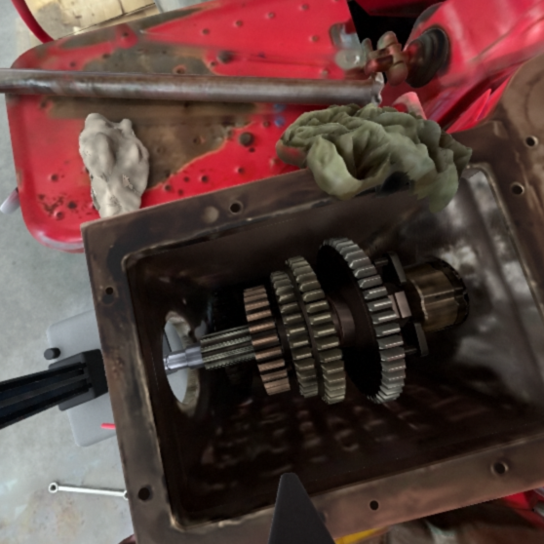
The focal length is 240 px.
- Estimate how far the green rag at column 331, row 134 lies from the steel gear shaft assembly at column 310, row 304 in the physical scene. In millimeters, please.
- ~141 millimeters.
- Looking at this photo, what's the depth of the green rag at column 331, row 134 (millimeters)?
- ~199 millimeters.
- Please verify whether the lens is less than 500 millimeters from the steel gear shaft assembly at column 310, row 304. Answer yes or no.
- Yes.
- Check: the spot at pixel column 524, row 88 nearer than 500 millimeters to camera? Answer yes or no.
- Yes.
- Work out how far the pry bar at column 209, row 92 is from the camera's viewpoint. In millimeters, please.
- ~270 millimeters.
- Of the spanner at column 93, row 489 and the spot at pixel column 25, row 188, is the latter farther from the camera? Answer yes or no.
- No.
- What's the depth of the spot at pixel column 133, row 94 in this frame (millimeters)?
- ~275 millimeters.
